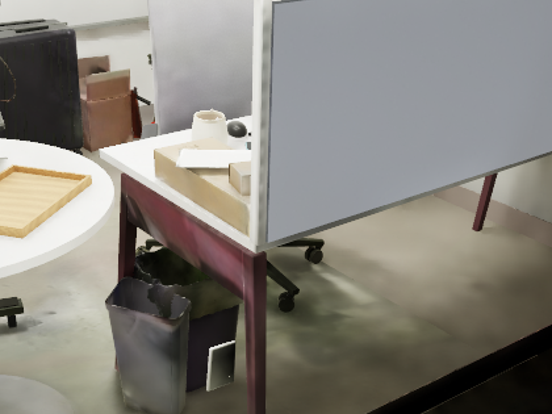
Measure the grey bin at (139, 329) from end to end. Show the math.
Physical span: about 38.9 cm
Opposite edges: (142, 411), (148, 283)
Span in the image = sqrt((148 - 142)^2 + (411 - 283)^2) = 128 px
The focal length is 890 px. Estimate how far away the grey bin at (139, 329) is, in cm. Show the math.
Distance = focal length * physical span / span in the image = 890 * 38.9 / 128 = 270.5 cm
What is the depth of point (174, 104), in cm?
320.3
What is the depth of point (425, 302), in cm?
332.7
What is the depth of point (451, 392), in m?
2.779
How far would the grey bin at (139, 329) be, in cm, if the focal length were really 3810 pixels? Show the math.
Distance = focal length * physical span / span in the image = 3810 * 38.9 / 128 = 1157.9 cm
